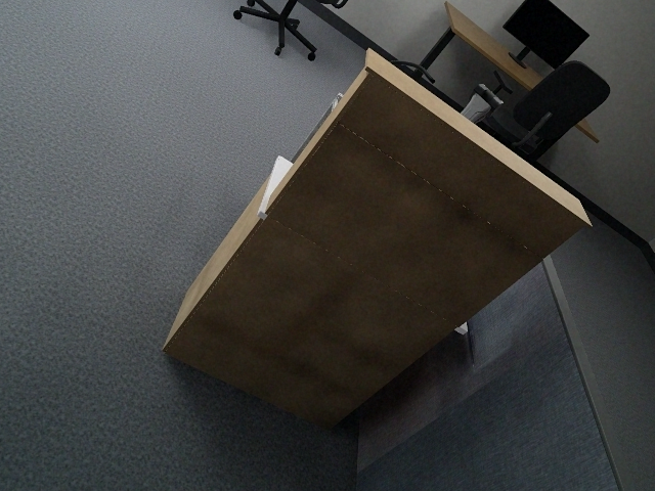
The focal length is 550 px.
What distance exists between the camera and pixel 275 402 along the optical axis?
5.887 ft

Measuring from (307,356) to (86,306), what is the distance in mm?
674

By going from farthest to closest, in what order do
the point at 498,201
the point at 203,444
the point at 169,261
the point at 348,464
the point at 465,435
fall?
1. the point at 169,261
2. the point at 348,464
3. the point at 203,444
4. the point at 465,435
5. the point at 498,201

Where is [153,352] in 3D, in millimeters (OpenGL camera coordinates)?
(-528, -324, -1673)

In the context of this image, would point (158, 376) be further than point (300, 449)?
No

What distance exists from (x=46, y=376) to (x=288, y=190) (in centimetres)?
80.9

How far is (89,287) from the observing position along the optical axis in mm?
1692

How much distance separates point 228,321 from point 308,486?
56.9 centimetres

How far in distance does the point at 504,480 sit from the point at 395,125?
0.837 metres

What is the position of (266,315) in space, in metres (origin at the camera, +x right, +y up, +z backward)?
(-0.171, -0.197, -1.554)

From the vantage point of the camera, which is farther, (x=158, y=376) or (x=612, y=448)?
(x=158, y=376)

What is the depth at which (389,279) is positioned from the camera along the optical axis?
1432 mm

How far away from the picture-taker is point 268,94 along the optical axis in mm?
3245

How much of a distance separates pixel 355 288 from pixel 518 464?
56.4 centimetres

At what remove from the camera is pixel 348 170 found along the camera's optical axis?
1246 mm

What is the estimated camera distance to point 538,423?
125.8 centimetres

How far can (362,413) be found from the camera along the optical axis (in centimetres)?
197.2

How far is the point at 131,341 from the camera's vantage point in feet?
5.432

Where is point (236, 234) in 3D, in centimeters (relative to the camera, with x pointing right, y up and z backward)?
(-25.5, 3.0, -155.9)

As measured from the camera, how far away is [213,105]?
2.806 m

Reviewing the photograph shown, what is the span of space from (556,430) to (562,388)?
9.7 centimetres

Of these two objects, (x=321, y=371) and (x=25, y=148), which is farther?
(x=25, y=148)

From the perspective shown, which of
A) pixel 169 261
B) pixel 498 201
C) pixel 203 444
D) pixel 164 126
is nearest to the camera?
pixel 498 201
